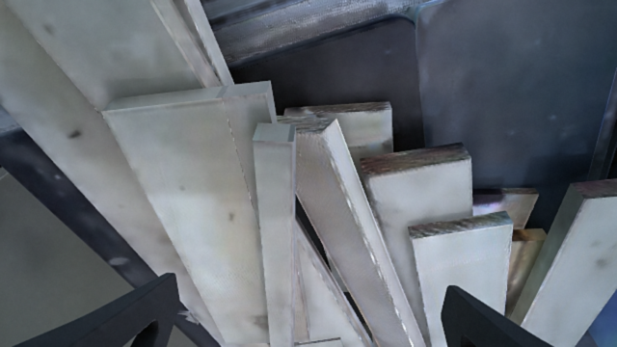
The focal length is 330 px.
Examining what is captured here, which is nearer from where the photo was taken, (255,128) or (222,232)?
(255,128)

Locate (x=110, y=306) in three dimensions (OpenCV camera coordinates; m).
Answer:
(-0.050, 0.033, 0.082)

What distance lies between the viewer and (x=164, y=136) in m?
0.167

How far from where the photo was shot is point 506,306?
327mm

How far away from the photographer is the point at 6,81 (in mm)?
201

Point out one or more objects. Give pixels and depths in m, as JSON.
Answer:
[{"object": "long board", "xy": [198, 16], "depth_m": 0.169}, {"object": "wooden board", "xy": [166, 142], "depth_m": 0.169}]

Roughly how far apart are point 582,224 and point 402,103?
0.485 ft

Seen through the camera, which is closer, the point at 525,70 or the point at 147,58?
the point at 147,58

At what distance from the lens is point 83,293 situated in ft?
1.610

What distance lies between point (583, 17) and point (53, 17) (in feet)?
0.892

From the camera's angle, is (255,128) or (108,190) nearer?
(255,128)

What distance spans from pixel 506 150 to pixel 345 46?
5.60 inches

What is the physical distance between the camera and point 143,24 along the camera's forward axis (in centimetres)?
14.8

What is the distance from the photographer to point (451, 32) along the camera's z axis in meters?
0.192

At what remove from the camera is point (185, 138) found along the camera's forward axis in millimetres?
167

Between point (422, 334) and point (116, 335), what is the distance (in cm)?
30.9

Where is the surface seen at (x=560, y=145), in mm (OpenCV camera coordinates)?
(181, -20, 235)

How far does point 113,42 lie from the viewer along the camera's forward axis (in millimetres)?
153
